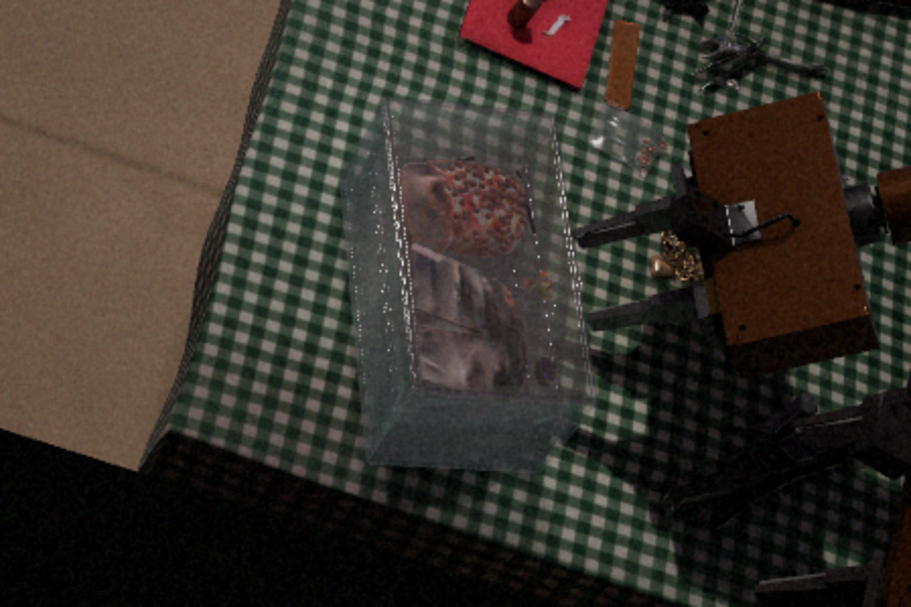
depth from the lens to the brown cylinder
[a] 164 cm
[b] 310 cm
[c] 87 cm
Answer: a
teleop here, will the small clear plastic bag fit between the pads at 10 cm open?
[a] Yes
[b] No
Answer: a
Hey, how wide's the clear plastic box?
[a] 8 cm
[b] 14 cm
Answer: b
